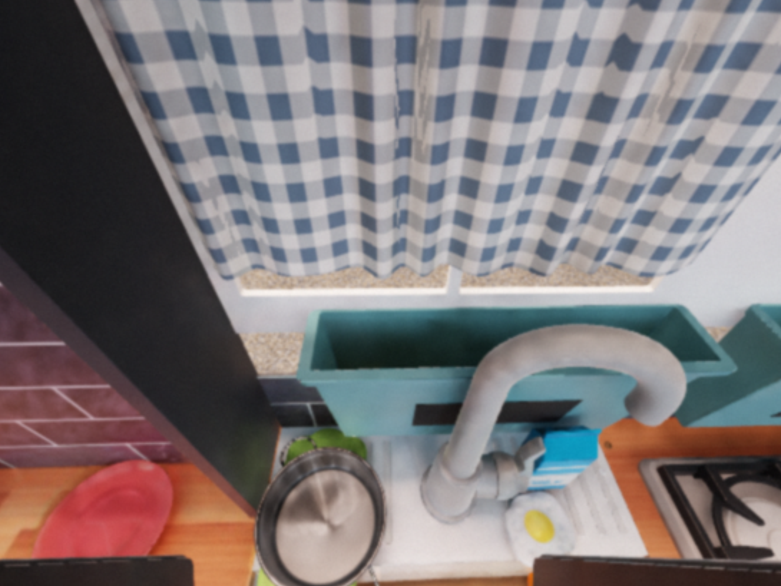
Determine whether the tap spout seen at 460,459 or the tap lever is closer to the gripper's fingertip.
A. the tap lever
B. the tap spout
B. the tap spout
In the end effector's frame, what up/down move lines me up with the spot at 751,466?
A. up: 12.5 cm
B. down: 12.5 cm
B. down: 12.5 cm
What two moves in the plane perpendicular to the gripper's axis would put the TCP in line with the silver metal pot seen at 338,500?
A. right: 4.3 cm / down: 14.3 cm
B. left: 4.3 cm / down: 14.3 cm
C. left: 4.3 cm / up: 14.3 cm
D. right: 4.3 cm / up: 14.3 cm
B. left: 4.3 cm / down: 14.3 cm
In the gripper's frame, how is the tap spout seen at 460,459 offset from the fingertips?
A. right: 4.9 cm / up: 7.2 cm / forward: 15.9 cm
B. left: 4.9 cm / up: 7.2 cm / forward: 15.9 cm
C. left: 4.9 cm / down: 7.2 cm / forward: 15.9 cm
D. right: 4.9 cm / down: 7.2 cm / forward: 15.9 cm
D. right: 4.9 cm / down: 7.2 cm / forward: 15.9 cm
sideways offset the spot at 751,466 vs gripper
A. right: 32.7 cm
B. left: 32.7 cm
A. right: 32.7 cm
